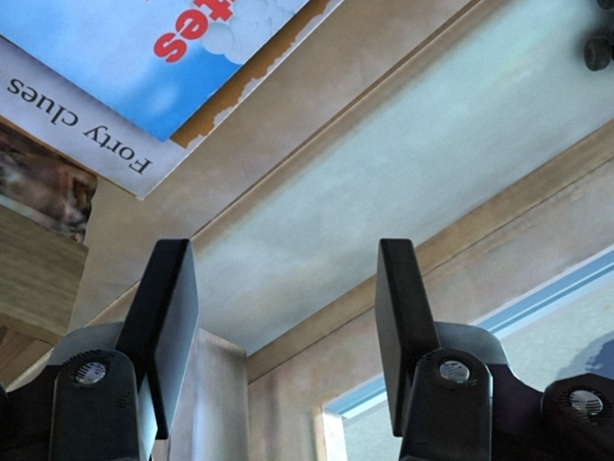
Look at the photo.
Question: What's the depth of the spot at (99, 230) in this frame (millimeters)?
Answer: 398 millimeters

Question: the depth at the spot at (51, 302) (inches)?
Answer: 10.6 inches

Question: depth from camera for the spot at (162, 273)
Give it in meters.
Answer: 0.122 meters

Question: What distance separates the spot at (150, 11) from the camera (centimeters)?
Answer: 23.7 centimeters

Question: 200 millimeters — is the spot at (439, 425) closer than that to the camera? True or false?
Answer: True

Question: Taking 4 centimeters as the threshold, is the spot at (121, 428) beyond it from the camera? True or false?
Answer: True

